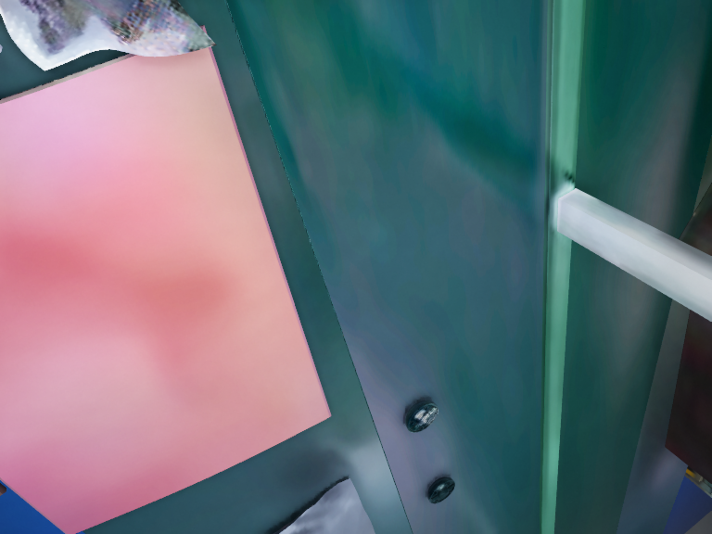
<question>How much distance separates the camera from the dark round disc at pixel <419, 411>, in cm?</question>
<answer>94 cm</answer>
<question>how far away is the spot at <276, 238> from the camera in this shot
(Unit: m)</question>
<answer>0.63 m</answer>
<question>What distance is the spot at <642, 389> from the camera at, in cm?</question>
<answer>151 cm</answer>
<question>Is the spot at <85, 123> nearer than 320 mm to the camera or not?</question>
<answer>no</answer>
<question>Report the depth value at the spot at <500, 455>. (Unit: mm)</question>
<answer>1249 mm</answer>
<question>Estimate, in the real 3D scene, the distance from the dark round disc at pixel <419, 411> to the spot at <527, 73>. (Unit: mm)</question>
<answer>587 mm</answer>
